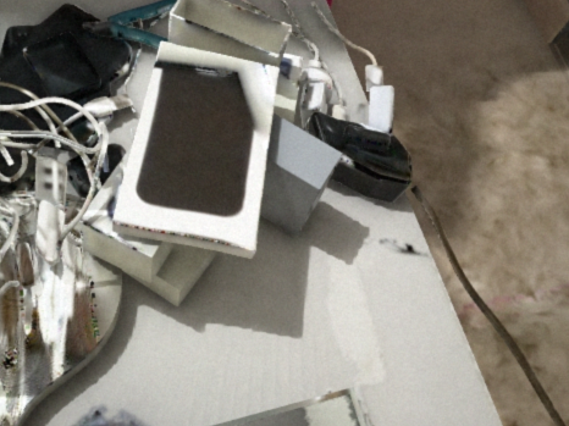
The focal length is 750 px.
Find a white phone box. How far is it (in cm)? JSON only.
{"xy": [178, 188], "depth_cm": 48.9}
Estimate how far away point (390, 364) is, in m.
0.571
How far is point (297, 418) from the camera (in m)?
0.521
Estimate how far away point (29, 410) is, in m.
0.500
